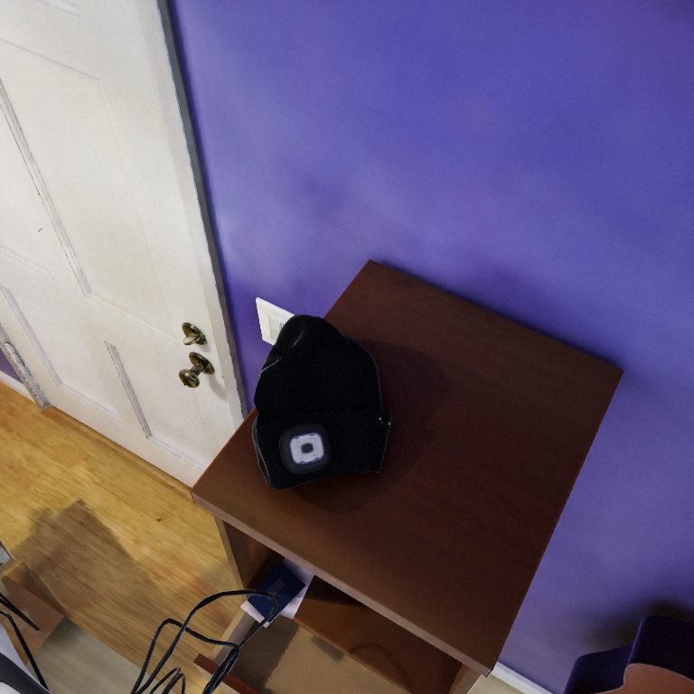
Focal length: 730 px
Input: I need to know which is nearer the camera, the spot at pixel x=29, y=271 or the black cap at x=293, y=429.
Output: the black cap at x=293, y=429
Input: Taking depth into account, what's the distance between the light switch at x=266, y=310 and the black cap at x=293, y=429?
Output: approximately 0.530 m
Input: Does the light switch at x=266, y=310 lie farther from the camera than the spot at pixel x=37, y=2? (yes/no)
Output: yes
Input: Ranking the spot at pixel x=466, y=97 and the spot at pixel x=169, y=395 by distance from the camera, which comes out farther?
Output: the spot at pixel x=169, y=395
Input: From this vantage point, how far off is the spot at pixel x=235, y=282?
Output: approximately 1.298 m
